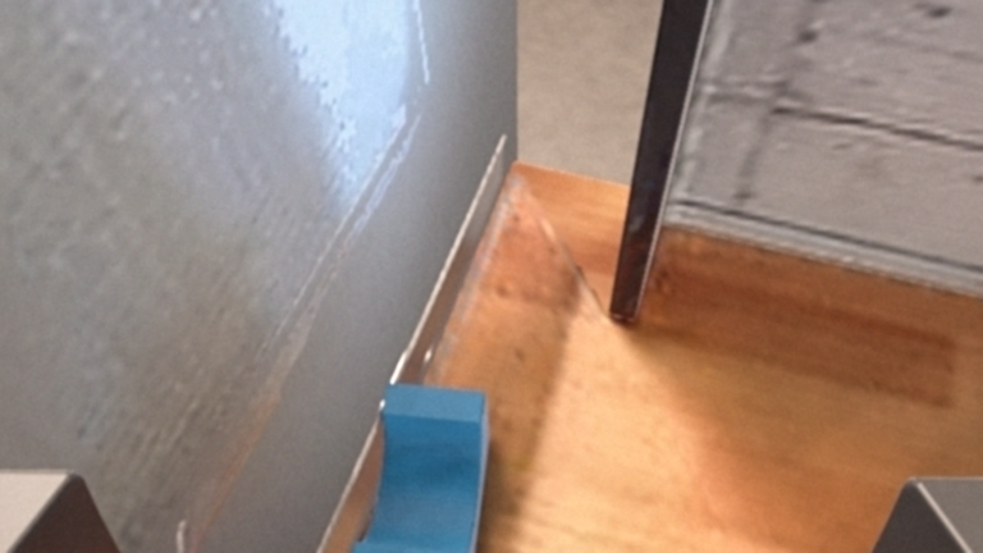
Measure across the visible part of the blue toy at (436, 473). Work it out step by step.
Physical span ≈ 3.1 cm
Opposite edges: (382, 467), (483, 480)
Apparent span = √((483 − 382)² + (480 − 467)²) = 102 px
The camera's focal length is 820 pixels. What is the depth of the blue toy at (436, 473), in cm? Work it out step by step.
Distance = focal length × physical span / apparent span = 820 × 3.1 / 102 = 24.9 cm
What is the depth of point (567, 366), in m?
0.281
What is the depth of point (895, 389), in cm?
27.3
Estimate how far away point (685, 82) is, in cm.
19.7
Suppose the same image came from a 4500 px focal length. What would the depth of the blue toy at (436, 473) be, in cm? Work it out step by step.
Distance = focal length × physical span / apparent span = 4500 × 3.1 / 102 = 136.8 cm
